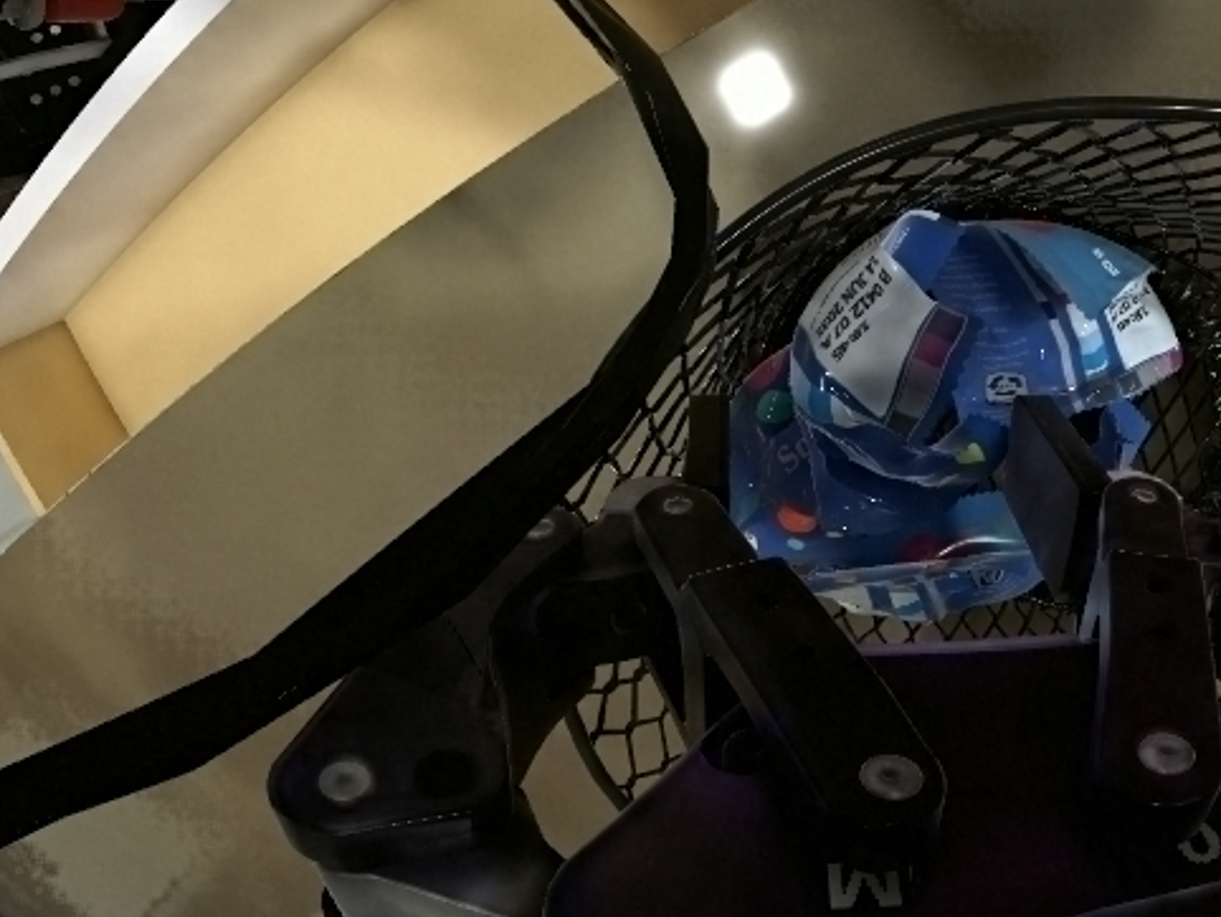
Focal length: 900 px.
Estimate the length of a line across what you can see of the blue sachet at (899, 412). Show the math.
True size: about 5.5 cm
Edge pixels: (863, 243), (922, 521)
Size in pixels = sqrt((922 - 863)^2 + (521 - 243)^2) = 284 px
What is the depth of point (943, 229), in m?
0.18
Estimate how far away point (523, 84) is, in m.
0.40
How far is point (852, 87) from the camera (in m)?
0.21
